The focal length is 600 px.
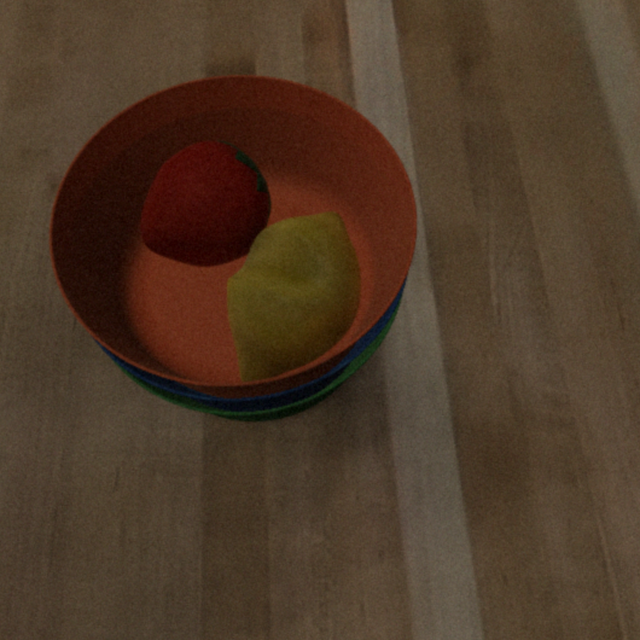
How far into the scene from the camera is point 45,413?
0.255 metres

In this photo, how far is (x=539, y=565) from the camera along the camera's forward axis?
0.227 m

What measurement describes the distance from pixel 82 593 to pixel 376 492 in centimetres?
11.9

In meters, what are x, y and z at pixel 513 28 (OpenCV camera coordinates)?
(0.109, -0.163, 0.347)

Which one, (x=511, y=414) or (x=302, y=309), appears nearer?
(x=302, y=309)

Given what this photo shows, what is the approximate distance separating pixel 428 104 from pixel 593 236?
0.110m

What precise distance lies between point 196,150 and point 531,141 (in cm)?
18.4

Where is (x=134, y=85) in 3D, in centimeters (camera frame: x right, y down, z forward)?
(-9.8, -12.4, 33.1)

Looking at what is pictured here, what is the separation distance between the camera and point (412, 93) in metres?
0.328

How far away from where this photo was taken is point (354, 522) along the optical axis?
235 millimetres

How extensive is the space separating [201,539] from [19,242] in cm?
16.5

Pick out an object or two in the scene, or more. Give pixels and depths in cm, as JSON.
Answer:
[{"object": "yellow toy", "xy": [274, 336], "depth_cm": 19.4}, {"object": "red strawberry", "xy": [221, 188], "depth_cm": 21.0}]

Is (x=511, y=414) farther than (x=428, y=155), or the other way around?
(x=428, y=155)

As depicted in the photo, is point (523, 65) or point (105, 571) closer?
point (105, 571)

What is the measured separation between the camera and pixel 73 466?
0.245 meters

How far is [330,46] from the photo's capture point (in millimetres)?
342

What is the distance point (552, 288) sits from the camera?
278 millimetres

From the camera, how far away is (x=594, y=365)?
0.858 ft
